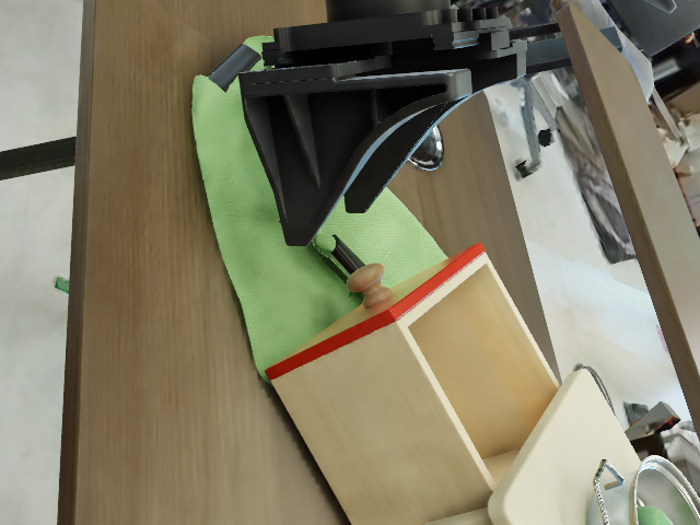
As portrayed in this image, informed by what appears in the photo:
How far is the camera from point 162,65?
1.447 ft

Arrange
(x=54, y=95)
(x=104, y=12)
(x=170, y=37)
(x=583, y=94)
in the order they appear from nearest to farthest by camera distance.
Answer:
1. (x=104, y=12)
2. (x=170, y=37)
3. (x=583, y=94)
4. (x=54, y=95)

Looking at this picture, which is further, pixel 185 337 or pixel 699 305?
pixel 699 305

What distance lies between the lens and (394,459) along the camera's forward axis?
361mm

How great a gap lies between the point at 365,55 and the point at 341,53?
12 millimetres

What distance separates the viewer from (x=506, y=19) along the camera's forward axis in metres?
0.338

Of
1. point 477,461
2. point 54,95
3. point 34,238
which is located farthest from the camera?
point 54,95

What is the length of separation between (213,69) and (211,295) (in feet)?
0.504

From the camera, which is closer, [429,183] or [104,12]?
[104,12]

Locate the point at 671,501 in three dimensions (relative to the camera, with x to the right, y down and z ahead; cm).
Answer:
(17.2, 12.8, 39.7)

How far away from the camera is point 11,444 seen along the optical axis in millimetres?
1000

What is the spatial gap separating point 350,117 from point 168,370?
14.7 cm

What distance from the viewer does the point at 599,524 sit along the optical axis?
349 mm

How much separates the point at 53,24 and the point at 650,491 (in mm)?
1307

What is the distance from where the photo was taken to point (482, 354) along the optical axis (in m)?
0.443

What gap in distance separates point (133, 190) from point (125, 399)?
11.2cm

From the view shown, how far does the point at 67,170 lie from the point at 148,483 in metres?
1.029

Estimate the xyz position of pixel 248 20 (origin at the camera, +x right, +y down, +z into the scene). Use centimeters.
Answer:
(-7.1, -17.1, 52.6)

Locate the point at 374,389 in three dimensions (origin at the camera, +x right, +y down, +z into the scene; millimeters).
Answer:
(12, 61, 355)

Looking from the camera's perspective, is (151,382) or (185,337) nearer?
(151,382)

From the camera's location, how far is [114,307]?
0.348 m

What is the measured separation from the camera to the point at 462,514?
346mm

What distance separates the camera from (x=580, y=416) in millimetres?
403
